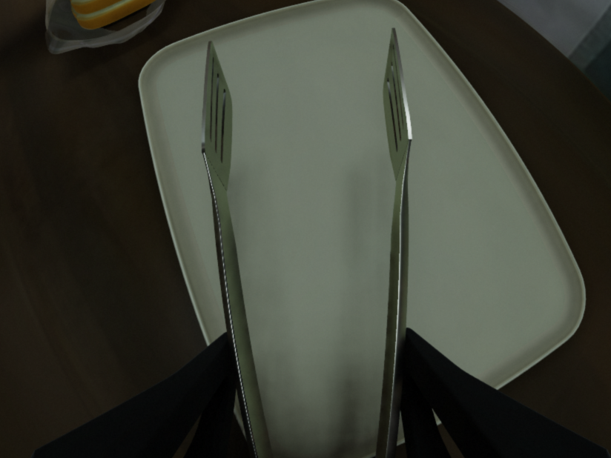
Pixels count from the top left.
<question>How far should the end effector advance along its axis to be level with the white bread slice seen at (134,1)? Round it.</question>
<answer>24 centimetres</answer>
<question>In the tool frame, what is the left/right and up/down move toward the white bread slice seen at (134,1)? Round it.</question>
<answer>17 centimetres left and 16 centimetres up</answer>
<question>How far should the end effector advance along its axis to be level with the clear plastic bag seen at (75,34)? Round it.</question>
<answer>22 centimetres</answer>
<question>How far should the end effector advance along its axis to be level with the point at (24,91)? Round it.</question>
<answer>19 centimetres</answer>
